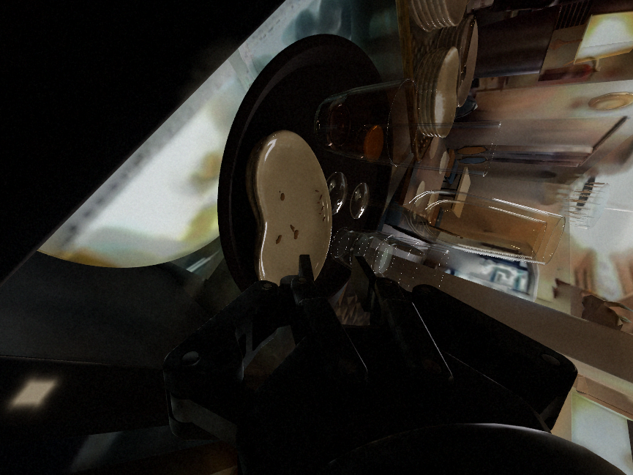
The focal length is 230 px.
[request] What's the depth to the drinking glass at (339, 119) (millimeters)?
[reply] It's roughly 235 mm from the lens.
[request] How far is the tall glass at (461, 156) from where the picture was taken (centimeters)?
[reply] The camera is 26.7 cm from the tall glass at (461, 156).
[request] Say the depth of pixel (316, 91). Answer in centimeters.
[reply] It's about 25.3 cm away.
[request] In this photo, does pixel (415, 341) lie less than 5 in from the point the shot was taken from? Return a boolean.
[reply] true
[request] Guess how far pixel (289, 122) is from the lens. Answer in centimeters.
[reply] 23.6 cm from the camera.
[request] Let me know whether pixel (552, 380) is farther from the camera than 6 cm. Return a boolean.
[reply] true
